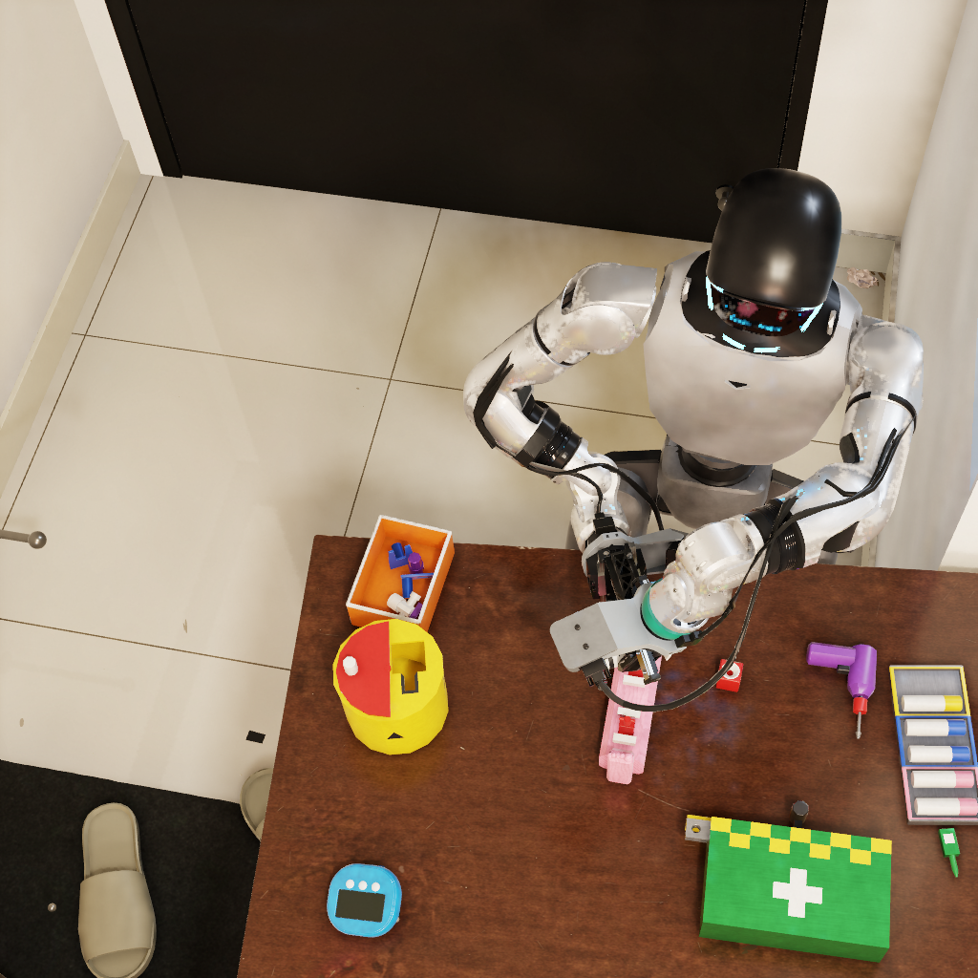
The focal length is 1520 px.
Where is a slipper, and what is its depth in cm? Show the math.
Position in the image: (112, 892)
Endpoints: (80, 890), (148, 890)
Size in the image = 148 − 80 = 68 px
Real size ≈ 10.1 cm
Distance = focal length × real size ÷ size in the image = 1520 × 10.1 ÷ 68 = 225.8 cm
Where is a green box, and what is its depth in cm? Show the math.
Position in the image: (848, 897)
Endpoints: (705, 862), (890, 888)
Size in the image = √((890 − 705)² + (888 − 862)²) = 187 px
Real size ≈ 18.2 cm
Distance = focal length × real size ÷ size in the image = 1520 × 18.2 ÷ 187 = 147.9 cm
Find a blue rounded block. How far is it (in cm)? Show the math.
Position in the image: (361, 892)
Endpoints: (327, 896), (401, 903)
Size in the image = √((401 − 327)² + (903 − 896)²) = 74 px
Real size ≈ 7.7 cm
Distance = focal length × real size ÷ size in the image = 1520 × 7.7 ÷ 74 = 158.2 cm
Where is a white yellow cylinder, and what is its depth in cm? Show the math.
Position in the image: (924, 703)
Endpoints: (901, 703), (962, 703)
Size in the image = 962 − 901 = 61 px
Real size ≈ 6.4 cm
Distance = focal length × real size ÷ size in the image = 1520 × 6.4 ÷ 61 = 159.5 cm
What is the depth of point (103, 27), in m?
2.782
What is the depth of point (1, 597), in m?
2.625
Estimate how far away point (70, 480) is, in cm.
274.2
